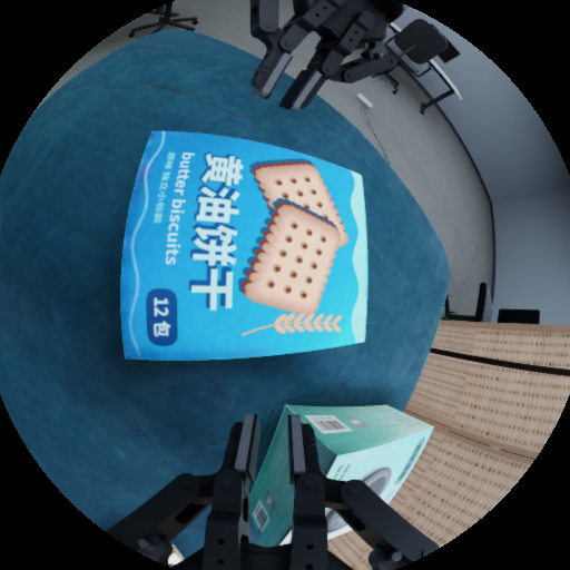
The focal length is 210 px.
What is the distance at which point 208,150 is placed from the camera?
0.10m

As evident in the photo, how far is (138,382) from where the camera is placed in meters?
0.13

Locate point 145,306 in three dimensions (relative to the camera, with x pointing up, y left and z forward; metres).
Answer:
(-0.011, 0.072, 0.091)

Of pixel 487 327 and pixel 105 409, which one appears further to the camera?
pixel 487 327

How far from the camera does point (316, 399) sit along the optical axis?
19.2 cm

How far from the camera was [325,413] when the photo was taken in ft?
0.58

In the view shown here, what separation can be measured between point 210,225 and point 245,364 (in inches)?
4.52

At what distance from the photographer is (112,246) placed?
12.3 centimetres

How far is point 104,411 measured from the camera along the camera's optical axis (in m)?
0.11

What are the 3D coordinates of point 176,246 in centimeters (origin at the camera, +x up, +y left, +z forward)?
(2.0, 5.7, 9.9)

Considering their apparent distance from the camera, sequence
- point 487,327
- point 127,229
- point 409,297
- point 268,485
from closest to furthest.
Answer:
point 127,229 → point 268,485 → point 409,297 → point 487,327

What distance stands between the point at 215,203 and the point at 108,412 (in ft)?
0.63

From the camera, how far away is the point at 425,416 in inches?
23.37

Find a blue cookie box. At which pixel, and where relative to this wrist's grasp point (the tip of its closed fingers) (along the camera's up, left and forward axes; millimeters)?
(282, 224), offset (119, -5, 25)

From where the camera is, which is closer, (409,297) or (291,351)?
(291,351)

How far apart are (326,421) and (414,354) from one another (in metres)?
0.19

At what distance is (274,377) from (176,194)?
0.16m

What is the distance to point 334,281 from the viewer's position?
5.39 inches
